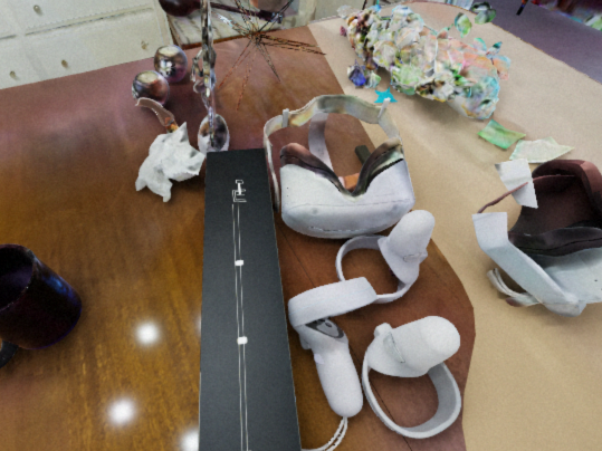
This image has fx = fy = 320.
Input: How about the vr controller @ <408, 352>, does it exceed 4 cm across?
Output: Yes.
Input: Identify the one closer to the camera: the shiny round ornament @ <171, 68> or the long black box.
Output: long black box
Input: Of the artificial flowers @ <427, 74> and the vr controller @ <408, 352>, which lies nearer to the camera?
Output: vr controller
